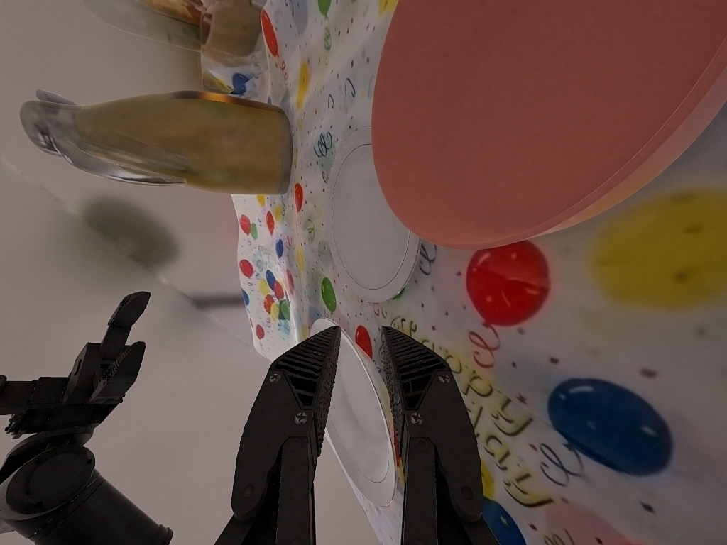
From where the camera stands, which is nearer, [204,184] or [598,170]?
[598,170]

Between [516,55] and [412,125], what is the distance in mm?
51

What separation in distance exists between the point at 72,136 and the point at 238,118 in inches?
6.94

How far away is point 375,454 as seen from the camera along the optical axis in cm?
26.8

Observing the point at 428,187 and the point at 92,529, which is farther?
the point at 92,529

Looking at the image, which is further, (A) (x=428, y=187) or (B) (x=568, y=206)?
(A) (x=428, y=187)

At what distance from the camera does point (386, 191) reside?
12.1 cm

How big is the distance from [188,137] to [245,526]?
1.241 ft

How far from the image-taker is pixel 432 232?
107mm

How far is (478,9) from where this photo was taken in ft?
0.34

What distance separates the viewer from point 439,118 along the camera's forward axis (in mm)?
136

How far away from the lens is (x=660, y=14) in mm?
74

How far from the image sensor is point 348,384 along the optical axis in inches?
12.52

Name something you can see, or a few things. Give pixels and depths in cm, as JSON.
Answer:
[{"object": "gold bottle-shaped container", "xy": [203, 155], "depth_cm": 30.7}]

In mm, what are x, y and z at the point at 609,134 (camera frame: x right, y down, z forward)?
(90, -51, 87)

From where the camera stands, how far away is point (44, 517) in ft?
1.02

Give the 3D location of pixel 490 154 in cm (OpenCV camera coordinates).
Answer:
(6.6, -6.1, 12.3)

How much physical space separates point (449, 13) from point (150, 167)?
1.217ft
